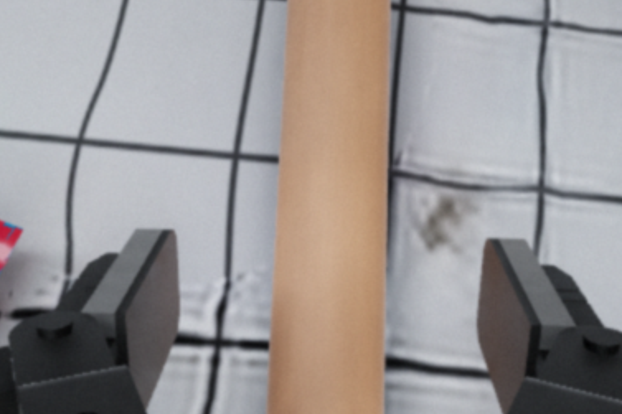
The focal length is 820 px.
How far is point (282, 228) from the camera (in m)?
0.187
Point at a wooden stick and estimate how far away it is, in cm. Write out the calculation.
Position in the image: (312, 276)
Edges: (280, 124), (389, 129)
Size in the image = √((389 − 280)² + (129 − 124)²) = 109 px
True size ≈ 2.6 cm
Distance = focal length × true size ÷ size in the image = 820 × 2.6 ÷ 109 = 19.6 cm
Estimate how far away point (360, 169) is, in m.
0.186
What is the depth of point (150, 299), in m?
0.136
